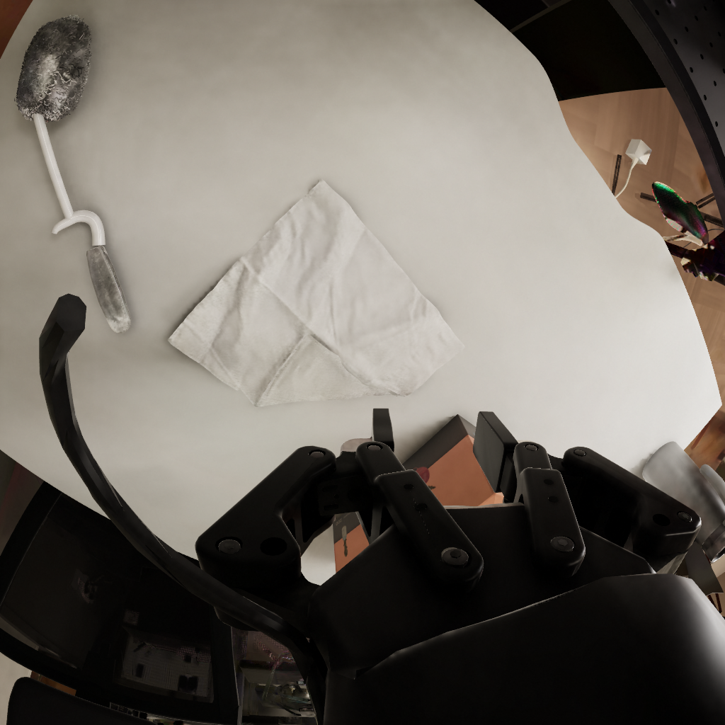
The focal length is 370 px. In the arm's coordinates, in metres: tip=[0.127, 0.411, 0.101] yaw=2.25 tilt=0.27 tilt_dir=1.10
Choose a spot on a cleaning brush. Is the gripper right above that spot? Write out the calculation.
Cleaning brush: at (47, 93)
Where the gripper would land: (378, 296)
Gap right in the image ≈ -0.280 m
Gap up in the image ≈ 0.212 m
Image right, in the arm's axes = (cos(yaw), sin(yaw)) = (cos(2.25), sin(2.25)) = (-0.628, 0.778)
Image up, in the arm's axes = (-sin(yaw), cos(yaw)) = (-0.778, -0.628)
Move = gap right · image right + gap up · image up = -0.280 · (-0.628, 0.778) + 0.212 · (-0.778, -0.628) = (0.011, -0.351) m
Goal = tip + move = (0.127, 0.411) + (0.011, -0.351) = (0.138, 0.060) m
Length of the move = √(0.011² + (-0.351)²) = 0.351 m
Lined up (within 0.02 m)? 0.351 ≥ 0.02, so no
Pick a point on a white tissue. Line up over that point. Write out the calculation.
White tissue: at (323, 264)
Where the gripper would land: (378, 296)
Gap right in the image ≈ -0.049 m
Gap up in the image ≈ 0.030 m
Image right, in the arm's axes = (cos(yaw), sin(yaw)) = (cos(2.25), sin(2.25)) = (-0.628, 0.778)
Image up, in the arm's axes = (-sin(yaw), cos(yaw)) = (-0.778, -0.628)
Move = gap right · image right + gap up · image up = -0.049 · (-0.628, 0.778) + 0.030 · (-0.778, -0.628) = (0.007, -0.057) m
Goal = tip + move = (0.127, 0.411) + (0.007, -0.057) = (0.134, 0.354) m
Length of the move = √(0.007² + (-0.057)²) = 0.057 m
Lined up to begin with (within 0.02 m)? 0.057 ≥ 0.02, so no
